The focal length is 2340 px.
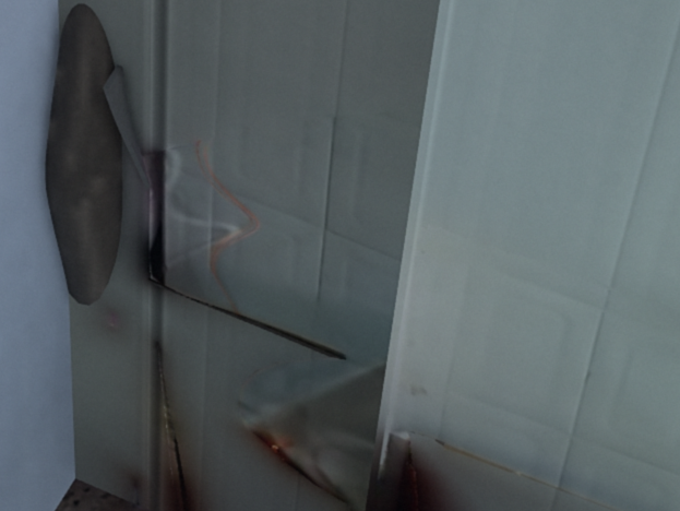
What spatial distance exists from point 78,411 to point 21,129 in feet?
3.199

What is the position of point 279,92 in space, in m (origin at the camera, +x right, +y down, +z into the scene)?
(-0.093, -0.252, 3.607)

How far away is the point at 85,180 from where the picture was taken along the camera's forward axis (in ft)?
12.733

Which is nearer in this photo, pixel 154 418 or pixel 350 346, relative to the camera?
pixel 350 346

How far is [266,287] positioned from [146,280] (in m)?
0.258

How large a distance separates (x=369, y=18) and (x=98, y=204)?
2.485ft

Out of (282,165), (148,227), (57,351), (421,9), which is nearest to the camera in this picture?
(421,9)

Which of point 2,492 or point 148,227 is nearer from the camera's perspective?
point 148,227

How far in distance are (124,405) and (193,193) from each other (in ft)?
2.382

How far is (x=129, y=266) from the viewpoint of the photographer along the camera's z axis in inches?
162.67

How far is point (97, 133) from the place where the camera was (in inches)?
149.98

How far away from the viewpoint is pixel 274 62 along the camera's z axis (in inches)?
140.22

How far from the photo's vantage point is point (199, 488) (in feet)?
15.058

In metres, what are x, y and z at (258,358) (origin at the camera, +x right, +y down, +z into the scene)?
(-0.146, 0.184, 4.169)

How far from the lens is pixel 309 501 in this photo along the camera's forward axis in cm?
444.9

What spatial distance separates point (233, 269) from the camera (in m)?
4.002

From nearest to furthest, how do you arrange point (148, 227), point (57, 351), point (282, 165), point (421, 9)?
1. point (421, 9)
2. point (282, 165)
3. point (148, 227)
4. point (57, 351)

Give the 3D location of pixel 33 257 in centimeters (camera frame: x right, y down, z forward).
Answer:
(-52.8, 0.3, 402.3)

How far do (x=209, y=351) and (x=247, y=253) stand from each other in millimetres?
329

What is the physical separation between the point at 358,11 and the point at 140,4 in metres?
0.391

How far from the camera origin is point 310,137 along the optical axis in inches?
143.86

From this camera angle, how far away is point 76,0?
365.6cm

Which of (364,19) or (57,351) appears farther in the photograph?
(57,351)
